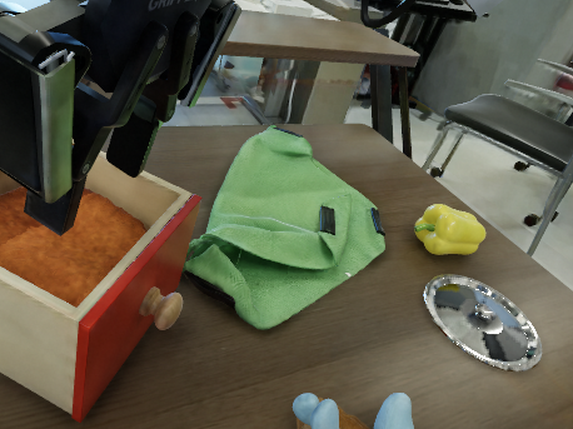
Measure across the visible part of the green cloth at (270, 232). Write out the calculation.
True span ≈ 14.8 cm
Edge pixels: (221, 185), (330, 290)
Apparent span = sqrt((330 - 221)^2 + (290 - 185)^2) = 151 px
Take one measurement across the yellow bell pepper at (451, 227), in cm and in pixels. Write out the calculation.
True span ≈ 4.8 cm
Edge pixels: (442, 254), (457, 210)
Apparent span = sqrt((457 - 442)^2 + (254 - 210)^2) = 46 px
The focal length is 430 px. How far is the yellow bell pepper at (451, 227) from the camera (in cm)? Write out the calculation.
Distance from the camera = focal length * true span / apparent span = 430 * 4.8 / 46 = 44.9 cm
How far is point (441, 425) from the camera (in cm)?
28.3
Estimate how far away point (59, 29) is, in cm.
12.2
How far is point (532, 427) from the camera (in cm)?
29.6
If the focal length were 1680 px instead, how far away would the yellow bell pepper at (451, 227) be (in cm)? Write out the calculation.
Distance from the camera = focal length * true span / apparent span = 1680 * 4.8 / 46 = 175.3 cm
